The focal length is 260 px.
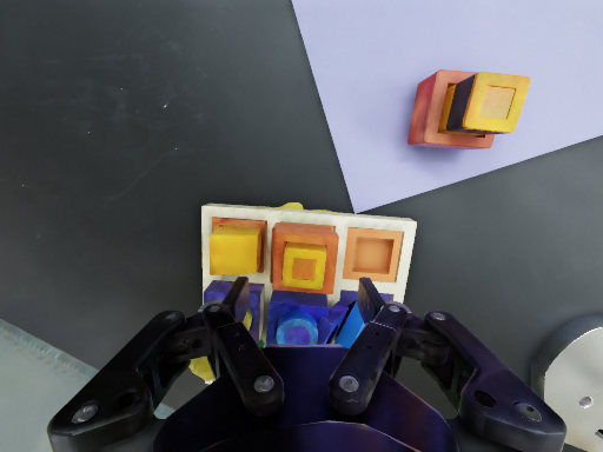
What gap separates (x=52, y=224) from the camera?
28.0 cm

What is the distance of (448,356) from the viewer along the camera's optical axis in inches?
4.82

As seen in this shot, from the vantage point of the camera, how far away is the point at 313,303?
0.241 m

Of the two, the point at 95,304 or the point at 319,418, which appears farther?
the point at 95,304

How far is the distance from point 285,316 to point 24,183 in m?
0.305

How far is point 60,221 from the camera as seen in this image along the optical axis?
0.916ft

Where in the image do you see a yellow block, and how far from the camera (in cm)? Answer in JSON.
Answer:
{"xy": [240, 252], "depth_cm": 23.9}

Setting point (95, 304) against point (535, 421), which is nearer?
point (535, 421)

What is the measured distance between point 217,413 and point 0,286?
397mm

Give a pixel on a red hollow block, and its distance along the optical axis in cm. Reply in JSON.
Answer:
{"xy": [424, 121], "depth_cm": 21.2}

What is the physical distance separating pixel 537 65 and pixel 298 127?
217 mm

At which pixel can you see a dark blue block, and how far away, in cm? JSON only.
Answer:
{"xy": [323, 327], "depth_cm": 23.3}

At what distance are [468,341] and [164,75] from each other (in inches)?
11.91

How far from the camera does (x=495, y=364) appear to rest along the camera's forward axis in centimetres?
9.0

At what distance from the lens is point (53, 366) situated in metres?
0.359

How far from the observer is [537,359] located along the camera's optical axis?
0.963 feet

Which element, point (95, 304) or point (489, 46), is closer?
point (489, 46)

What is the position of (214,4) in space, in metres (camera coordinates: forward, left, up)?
(0.227, 0.076, 0.194)

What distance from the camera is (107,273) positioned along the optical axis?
29.2 centimetres

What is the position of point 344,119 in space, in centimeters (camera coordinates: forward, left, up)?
(24.3, -4.0, 10.0)
